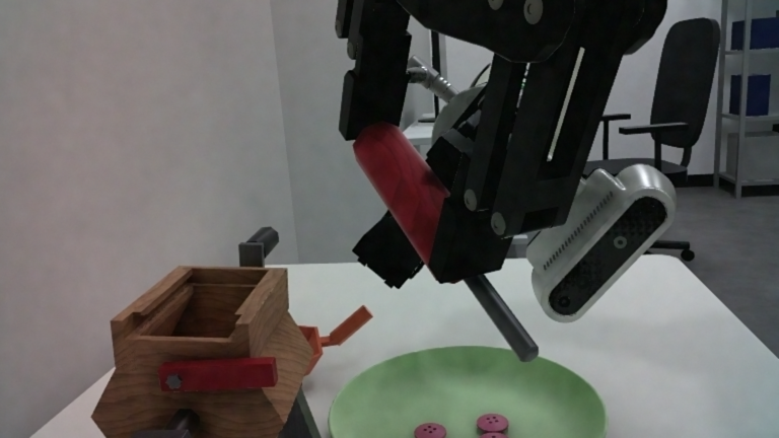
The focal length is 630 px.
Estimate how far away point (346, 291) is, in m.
0.769
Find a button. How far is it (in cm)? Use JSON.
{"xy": [494, 421], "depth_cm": 45.4}
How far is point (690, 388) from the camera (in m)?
0.493
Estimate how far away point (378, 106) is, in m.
0.181
